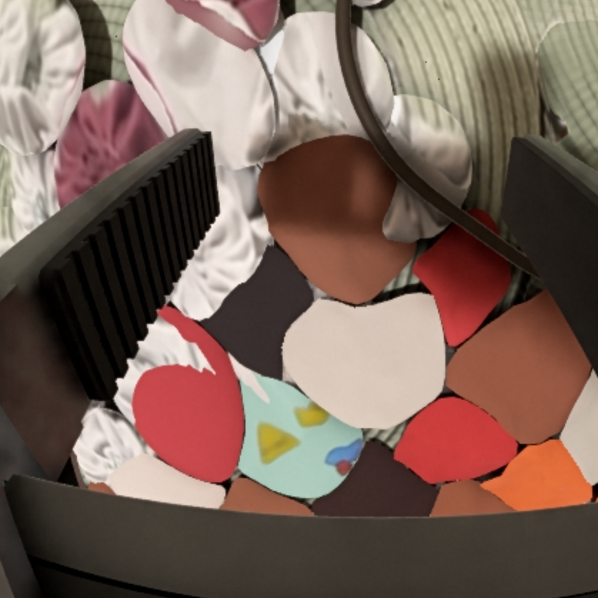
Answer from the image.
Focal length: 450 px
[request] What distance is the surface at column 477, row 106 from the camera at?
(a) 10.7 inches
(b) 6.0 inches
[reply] (b)
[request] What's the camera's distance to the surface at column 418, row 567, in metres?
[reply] 0.018 metres.
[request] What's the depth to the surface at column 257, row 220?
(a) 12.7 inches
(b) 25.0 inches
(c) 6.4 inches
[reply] (c)
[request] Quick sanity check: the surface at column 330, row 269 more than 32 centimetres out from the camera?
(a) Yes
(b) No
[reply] (b)
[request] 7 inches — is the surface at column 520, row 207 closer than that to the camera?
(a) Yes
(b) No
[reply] (a)
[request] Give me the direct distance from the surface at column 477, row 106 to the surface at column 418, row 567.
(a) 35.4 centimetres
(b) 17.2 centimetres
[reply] (b)
